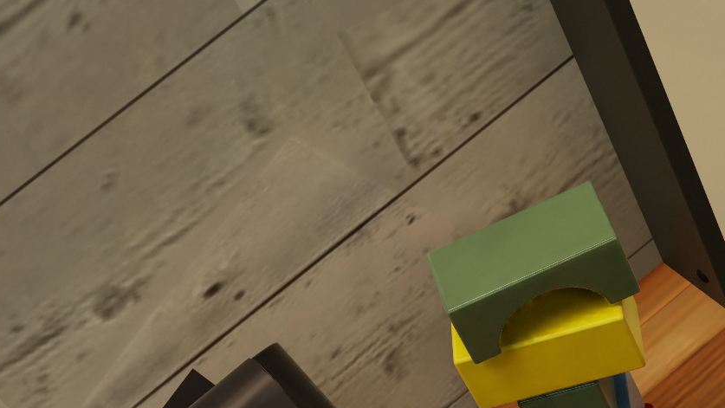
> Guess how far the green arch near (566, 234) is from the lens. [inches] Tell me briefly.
Close to 25.6 inches.
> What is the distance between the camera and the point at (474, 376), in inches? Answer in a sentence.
I'd estimate 26.7 inches.
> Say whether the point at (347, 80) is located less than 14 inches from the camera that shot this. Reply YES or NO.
NO
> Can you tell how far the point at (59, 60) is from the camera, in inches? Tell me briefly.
Around 24.7 inches.
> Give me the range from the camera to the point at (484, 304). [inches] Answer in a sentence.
It's roughly 25.5 inches from the lens.
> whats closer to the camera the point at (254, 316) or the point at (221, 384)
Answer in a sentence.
The point at (221, 384) is closest.
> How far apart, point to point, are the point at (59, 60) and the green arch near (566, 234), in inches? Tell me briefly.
Around 6.8 inches.
